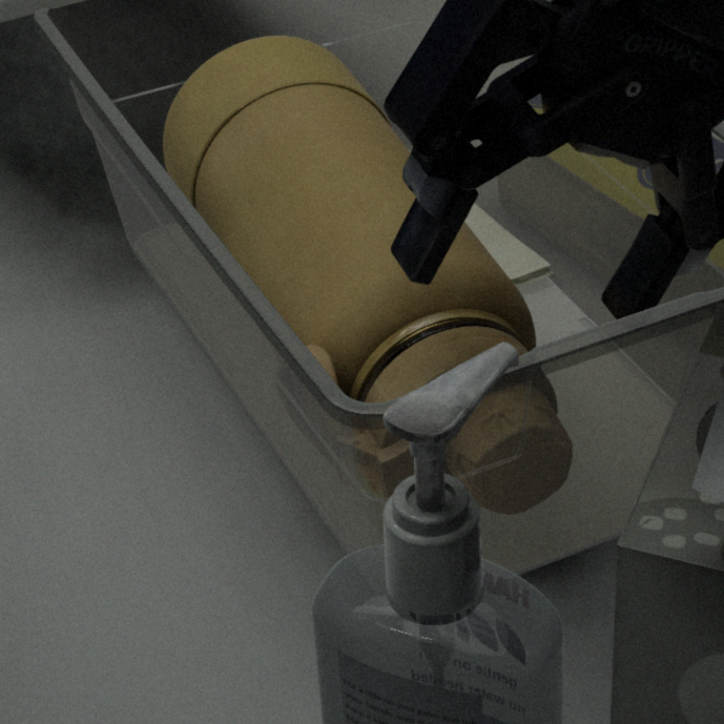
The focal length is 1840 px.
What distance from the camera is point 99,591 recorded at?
0.670 metres

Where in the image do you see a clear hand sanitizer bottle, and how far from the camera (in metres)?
[445,655], 0.492 metres

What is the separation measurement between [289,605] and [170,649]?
4.5 centimetres

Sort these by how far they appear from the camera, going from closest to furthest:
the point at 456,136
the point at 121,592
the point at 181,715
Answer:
the point at 456,136 → the point at 181,715 → the point at 121,592

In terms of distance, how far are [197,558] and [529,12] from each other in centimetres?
24.4

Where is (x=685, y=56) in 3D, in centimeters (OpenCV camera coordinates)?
(10.4, -9.8, 59.1)

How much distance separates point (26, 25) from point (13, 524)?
0.419 metres

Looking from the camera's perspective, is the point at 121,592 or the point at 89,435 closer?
the point at 121,592

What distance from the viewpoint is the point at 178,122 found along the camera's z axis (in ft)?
2.595

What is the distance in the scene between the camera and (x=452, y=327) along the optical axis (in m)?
0.650

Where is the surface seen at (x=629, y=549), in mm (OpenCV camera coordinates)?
(71, 49, 488)

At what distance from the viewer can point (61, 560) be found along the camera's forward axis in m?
0.684

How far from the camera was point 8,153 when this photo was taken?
92.1cm

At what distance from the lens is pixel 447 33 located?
0.570 m

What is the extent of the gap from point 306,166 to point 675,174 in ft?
0.528

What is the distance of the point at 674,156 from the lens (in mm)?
617

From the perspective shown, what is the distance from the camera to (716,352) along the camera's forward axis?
0.552m

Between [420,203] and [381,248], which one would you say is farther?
[381,248]
